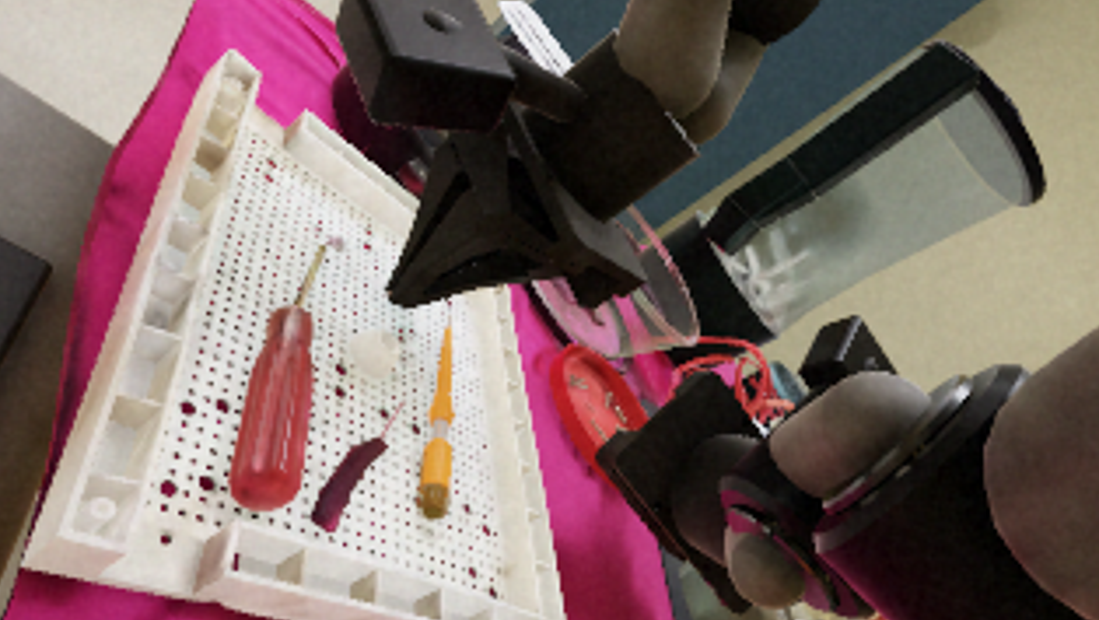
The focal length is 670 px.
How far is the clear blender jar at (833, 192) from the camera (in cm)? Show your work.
Actual size ≈ 13.9 cm
Opposite edges: (804, 140), (879, 272)
Apparent size = √((879 − 804)² + (272 − 140)²) = 152 px
Depth = focal length × actual size / apparent size = 670 × 13.9 / 152 = 61.3 cm
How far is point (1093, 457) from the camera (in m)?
0.099
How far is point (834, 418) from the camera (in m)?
0.161
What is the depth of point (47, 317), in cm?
30.5
